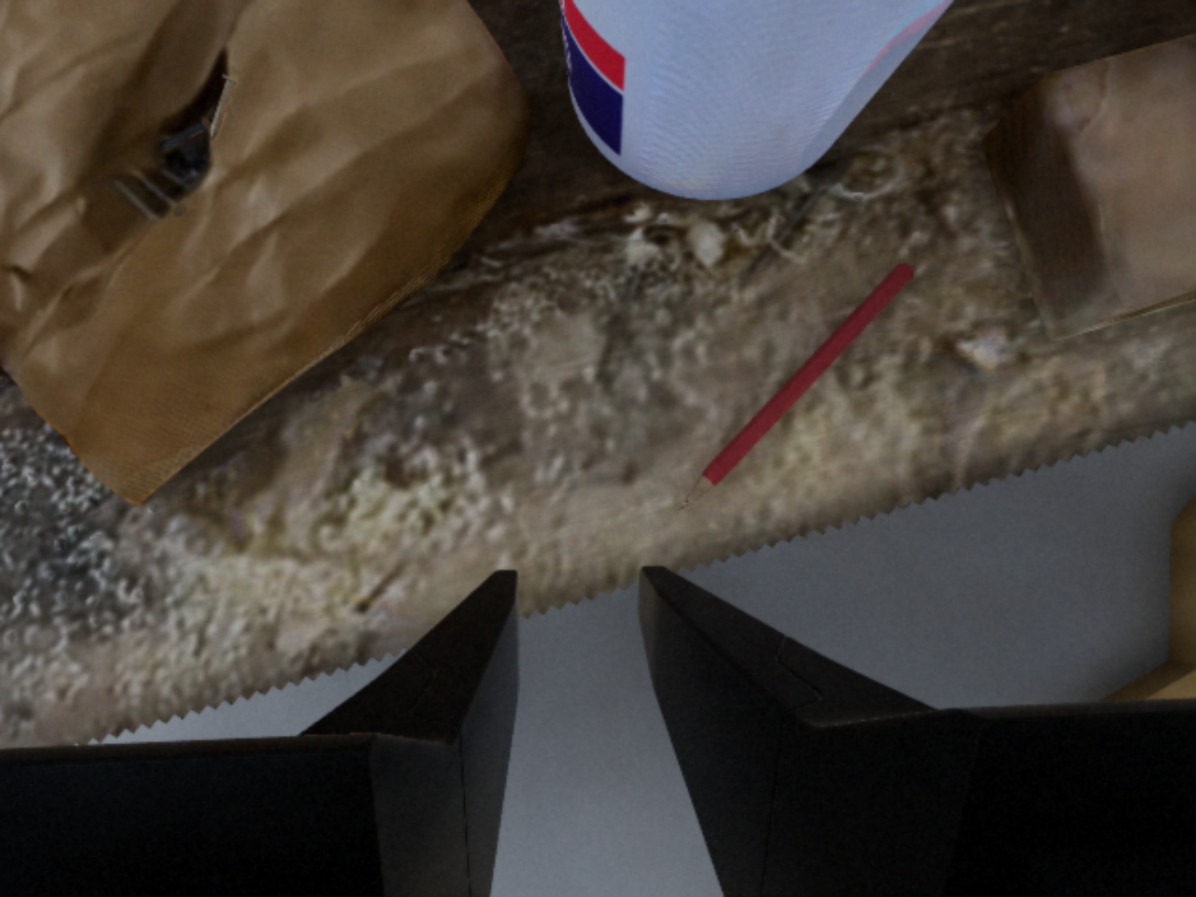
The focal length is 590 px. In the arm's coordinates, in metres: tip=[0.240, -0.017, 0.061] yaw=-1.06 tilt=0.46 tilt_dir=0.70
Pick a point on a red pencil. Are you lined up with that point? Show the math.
Red pencil: at (789, 391)
Spot straight below the gripper: (581, 578)
Error right in the picture: about 0.064 m
Error up in the picture: about 0.053 m
Picture right, in the arm's axes = (cos(yaw), sin(yaw)) = (cos(-1.06), sin(-1.06)) = (0.489, -0.872)
Picture up, in the arm's axes = (-sin(yaw), cos(yaw)) = (0.872, 0.489)
Move = error right * picture right + error up * picture up = 0.064 * (0.489, -0.872) + 0.053 * (0.872, 0.489) = (0.078, -0.030) m
Goal = tip + move = (0.240, -0.017) + (0.078, -0.030) = (0.318, -0.047) m
Length of the move = sqrt(0.078^2 + (-0.030)^2) = 0.084 m
Lined up (within 0.02 m)? 0.084 >= 0.02, so no
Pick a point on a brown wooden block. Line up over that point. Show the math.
Brown wooden block: at (1174, 124)
Spot straight below the gripper: (581, 578)
Error right in the picture: about 0.164 m
Error up in the picture: about 0.118 m
Picture right, in the arm's axes = (cos(yaw), sin(yaw)) = (cos(-1.06), sin(-1.06)) = (0.489, -0.872)
Picture up, in the arm's axes = (-sin(yaw), cos(yaw)) = (0.872, 0.489)
Move = error right * picture right + error up * picture up = 0.164 * (0.489, -0.872) + 0.118 * (0.872, 0.489) = (0.183, -0.085) m
Goal = tip + move = (0.240, -0.017) + (0.183, -0.085) = (0.423, -0.102) m
Length of the move = sqrt(0.183^2 + (-0.085)^2) = 0.202 m
Lined up to begin with (within 0.02 m)? 0.202 >= 0.02, so no
